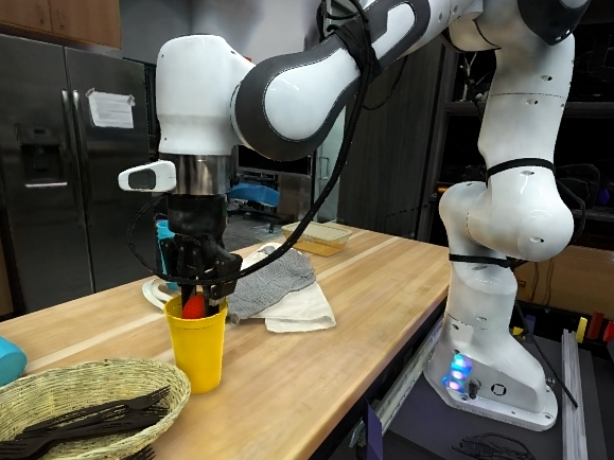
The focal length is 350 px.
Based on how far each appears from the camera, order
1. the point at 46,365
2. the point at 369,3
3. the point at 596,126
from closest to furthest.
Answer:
the point at 369,3 < the point at 46,365 < the point at 596,126

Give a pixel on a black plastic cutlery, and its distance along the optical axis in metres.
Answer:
(30, 448), 0.365 metres

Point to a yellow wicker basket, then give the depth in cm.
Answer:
(121,377), 46.3 cm

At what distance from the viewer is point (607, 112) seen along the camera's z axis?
131.8 cm

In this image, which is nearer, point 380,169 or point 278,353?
point 278,353

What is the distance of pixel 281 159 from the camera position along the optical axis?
365 millimetres

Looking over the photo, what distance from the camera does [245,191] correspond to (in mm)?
471

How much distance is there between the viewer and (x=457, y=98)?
1730 mm

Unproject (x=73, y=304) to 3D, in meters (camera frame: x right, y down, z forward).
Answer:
(-0.487, 0.156, 0.708)

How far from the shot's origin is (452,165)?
5.903 ft

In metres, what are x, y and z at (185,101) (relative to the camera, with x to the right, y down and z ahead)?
(-0.133, -0.140, 0.376)

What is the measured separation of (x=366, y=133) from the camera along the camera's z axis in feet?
5.26

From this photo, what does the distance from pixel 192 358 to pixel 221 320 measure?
6.3 centimetres

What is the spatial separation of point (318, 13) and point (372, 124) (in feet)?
4.21

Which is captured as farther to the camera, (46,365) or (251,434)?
(46,365)

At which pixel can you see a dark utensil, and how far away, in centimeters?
(79, 423), 39.6 centimeters

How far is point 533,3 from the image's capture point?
43.7cm

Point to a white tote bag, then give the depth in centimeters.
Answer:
(318, 316), 68.0 centimeters

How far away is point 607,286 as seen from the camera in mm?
1344

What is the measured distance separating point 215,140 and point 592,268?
1548 millimetres

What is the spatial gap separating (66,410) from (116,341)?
17.0 centimetres
